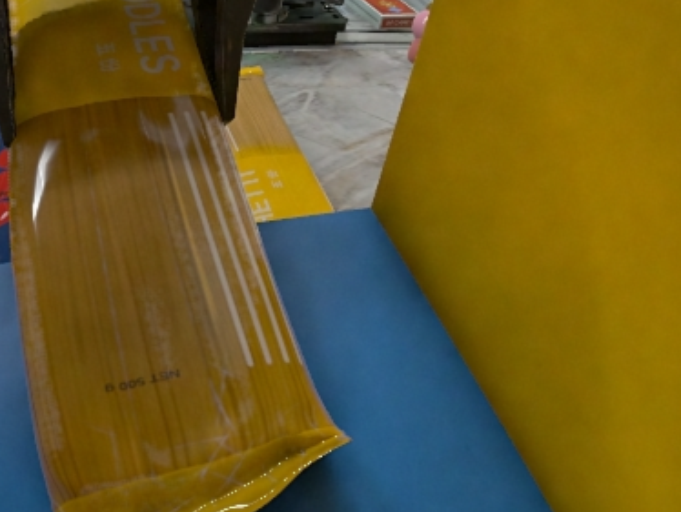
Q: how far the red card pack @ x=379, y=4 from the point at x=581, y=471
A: Best guess: 0.685 metres.
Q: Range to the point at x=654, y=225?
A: About 0.130 metres.
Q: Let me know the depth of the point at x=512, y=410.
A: Maybe 0.186 metres.
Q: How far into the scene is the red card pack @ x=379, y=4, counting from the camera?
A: Close to 0.742 metres.
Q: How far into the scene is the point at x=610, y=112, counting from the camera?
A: About 0.137 metres.
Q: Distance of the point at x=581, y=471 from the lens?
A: Close to 0.159 metres.
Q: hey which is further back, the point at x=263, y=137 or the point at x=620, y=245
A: The point at x=263, y=137 sits farther back.
